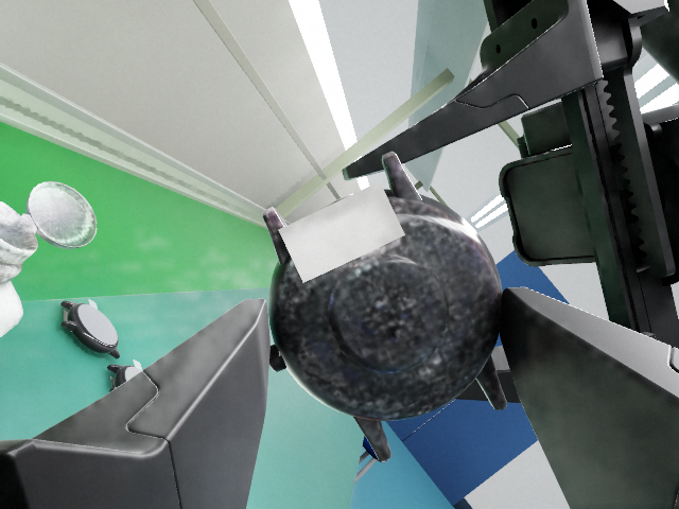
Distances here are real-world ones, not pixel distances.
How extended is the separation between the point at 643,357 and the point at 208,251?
37.58 inches

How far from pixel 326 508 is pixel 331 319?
57.2cm

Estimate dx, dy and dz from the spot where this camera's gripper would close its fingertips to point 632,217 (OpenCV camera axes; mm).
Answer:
(88, -24, 75)

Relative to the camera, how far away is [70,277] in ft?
1.651

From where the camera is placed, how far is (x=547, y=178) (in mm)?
242

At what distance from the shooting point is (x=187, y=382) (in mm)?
72

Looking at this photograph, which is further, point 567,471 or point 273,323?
point 273,323

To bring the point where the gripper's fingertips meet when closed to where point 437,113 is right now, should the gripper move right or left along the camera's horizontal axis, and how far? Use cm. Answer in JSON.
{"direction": "right", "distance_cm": 2.1}

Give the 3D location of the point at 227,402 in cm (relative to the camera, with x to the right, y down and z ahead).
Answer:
(-1.5, 2.0, 7.8)

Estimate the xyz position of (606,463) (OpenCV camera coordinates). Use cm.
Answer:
(3.5, 2.8, 7.6)

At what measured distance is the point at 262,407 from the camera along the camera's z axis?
0.321ft

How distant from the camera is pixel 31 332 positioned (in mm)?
383

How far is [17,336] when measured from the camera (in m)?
0.367

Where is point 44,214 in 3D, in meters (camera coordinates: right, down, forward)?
(-0.136, -0.018, 0.265)

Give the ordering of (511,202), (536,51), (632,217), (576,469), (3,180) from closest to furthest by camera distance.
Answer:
(576,469), (536,51), (632,217), (511,202), (3,180)

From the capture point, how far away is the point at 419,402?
109mm

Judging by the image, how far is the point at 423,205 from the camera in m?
0.106

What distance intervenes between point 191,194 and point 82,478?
116.1 centimetres

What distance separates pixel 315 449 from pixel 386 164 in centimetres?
67.0

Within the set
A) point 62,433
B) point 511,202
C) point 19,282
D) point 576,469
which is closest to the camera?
point 62,433

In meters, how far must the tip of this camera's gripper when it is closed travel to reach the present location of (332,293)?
0.011

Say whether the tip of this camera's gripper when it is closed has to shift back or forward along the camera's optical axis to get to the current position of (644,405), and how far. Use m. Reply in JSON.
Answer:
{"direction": "back", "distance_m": 0.044}

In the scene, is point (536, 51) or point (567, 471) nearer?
point (567, 471)

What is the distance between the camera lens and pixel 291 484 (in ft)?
1.902

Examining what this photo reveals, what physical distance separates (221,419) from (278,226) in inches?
1.62

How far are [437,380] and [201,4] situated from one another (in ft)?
2.387

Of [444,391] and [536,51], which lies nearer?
[444,391]
